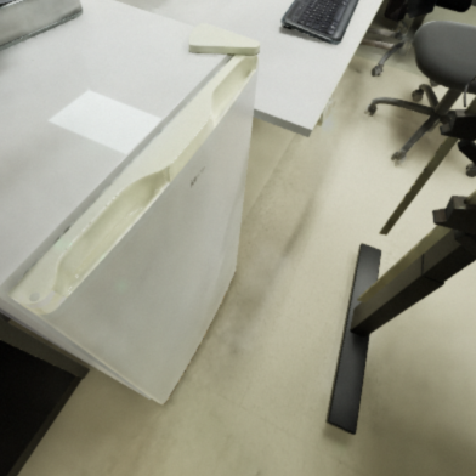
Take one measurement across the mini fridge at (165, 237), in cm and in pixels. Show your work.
True span ≈ 44.7 cm
Edges: (85, 350), (252, 117)
Span in pixels = √((252 - 85)² + (350 - 117)²) = 287 px
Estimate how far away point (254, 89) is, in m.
0.569
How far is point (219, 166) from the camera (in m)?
0.533
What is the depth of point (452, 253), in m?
0.618
